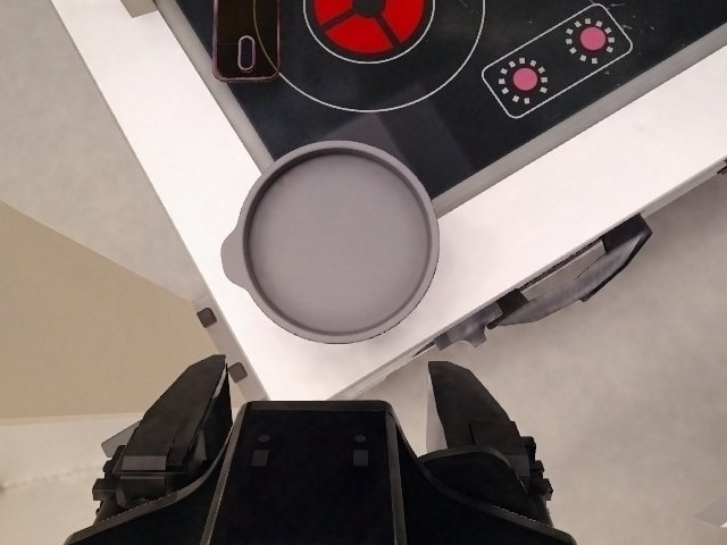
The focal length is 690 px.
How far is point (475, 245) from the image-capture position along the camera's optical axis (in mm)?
305

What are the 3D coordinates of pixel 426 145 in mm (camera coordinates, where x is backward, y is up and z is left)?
(-309, 57, -28)

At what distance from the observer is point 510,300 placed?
454 mm

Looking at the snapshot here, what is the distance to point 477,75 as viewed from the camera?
31.5cm

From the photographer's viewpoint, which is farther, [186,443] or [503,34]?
[503,34]

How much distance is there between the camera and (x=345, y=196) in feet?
0.745

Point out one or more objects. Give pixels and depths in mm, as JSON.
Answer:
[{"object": "clear brown toy pan", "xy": [256, 13], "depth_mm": 298}]

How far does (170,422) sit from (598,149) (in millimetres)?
233

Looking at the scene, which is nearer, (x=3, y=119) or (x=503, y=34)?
(x=503, y=34)

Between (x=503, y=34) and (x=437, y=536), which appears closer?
(x=437, y=536)

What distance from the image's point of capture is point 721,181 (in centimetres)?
100.9

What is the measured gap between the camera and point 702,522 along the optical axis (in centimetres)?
92.4

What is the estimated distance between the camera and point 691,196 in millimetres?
1006

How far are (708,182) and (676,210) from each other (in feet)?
0.213

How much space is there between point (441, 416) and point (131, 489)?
0.070 m

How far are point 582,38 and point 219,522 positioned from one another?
0.940 feet

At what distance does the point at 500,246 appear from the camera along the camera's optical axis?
304 millimetres

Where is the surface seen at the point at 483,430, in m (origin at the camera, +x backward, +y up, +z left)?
(-0.153, -0.035, -0.026)
